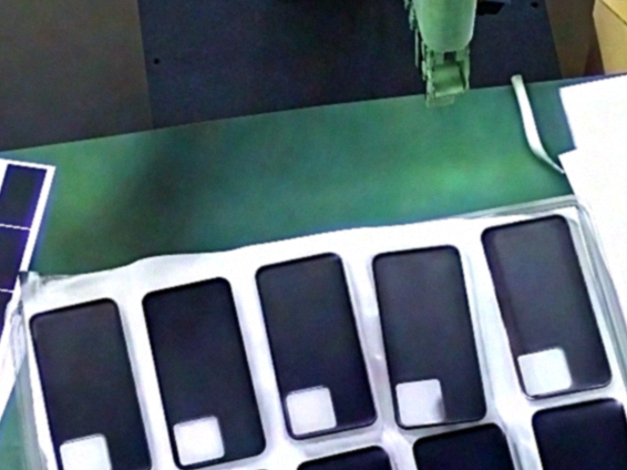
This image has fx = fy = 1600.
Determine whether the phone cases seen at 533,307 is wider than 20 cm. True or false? False.
